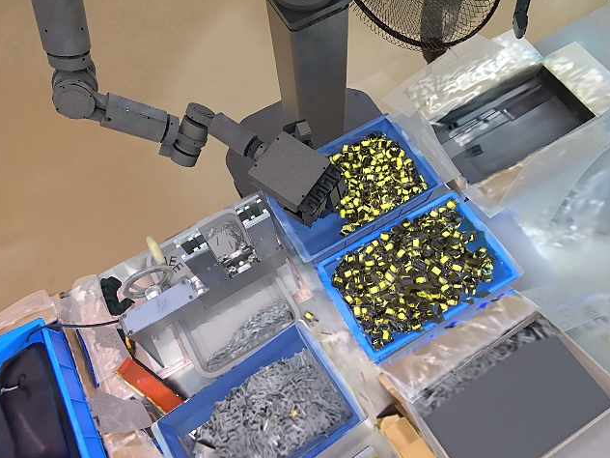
[request] What distance is there between the spot at (203, 328) and the spot at (313, 70)? Use m. Return JSON.
[reply] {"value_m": 0.647}
[request] What distance is there between the spot at (336, 391) and the spot at (400, 229)? Use m. Return JSON.
[reply] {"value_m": 0.368}
[request] What distance is there between the spot at (206, 369) and the spot at (312, 427)? Use m. Return JSON.
[reply] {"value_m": 0.258}
[request] Relative to the camera, is the spot at (400, 229) nearer than the spot at (356, 142)? Return JSON.
[reply] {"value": true}
